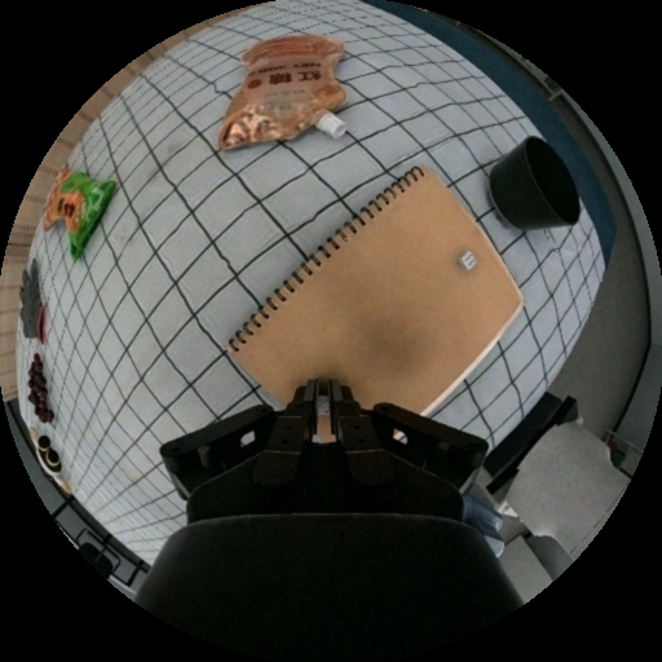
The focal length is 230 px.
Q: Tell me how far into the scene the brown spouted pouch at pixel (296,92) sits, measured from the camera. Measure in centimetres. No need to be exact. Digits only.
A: 11
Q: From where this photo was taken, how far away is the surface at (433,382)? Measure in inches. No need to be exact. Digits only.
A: 6
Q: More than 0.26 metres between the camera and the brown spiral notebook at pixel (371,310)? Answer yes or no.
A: no
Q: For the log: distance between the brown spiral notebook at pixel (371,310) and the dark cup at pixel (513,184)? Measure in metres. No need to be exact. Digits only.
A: 0.15
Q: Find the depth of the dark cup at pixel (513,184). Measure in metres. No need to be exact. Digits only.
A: 0.11
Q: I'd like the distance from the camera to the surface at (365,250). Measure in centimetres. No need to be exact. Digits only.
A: 15
